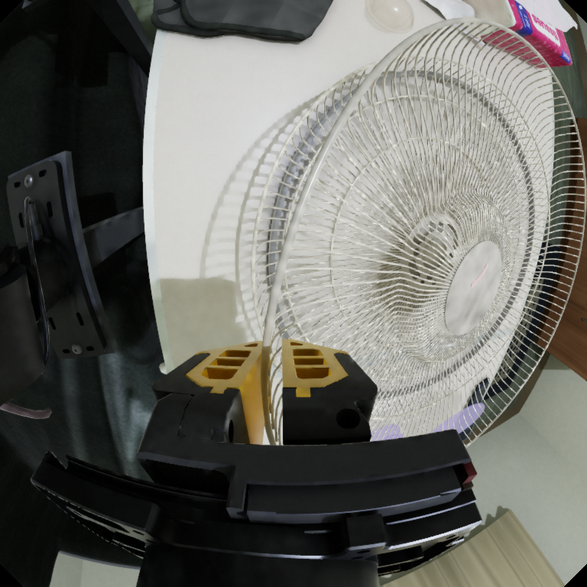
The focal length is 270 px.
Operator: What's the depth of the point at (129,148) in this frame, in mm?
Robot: 461 mm
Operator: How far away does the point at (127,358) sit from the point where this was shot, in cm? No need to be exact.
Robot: 43 cm
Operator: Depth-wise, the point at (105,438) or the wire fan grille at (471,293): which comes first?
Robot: the wire fan grille at (471,293)
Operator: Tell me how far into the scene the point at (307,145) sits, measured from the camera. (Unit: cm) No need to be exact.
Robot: 21 cm
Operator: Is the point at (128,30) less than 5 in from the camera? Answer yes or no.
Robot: no
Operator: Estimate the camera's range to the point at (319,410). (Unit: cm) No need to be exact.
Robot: 6 cm
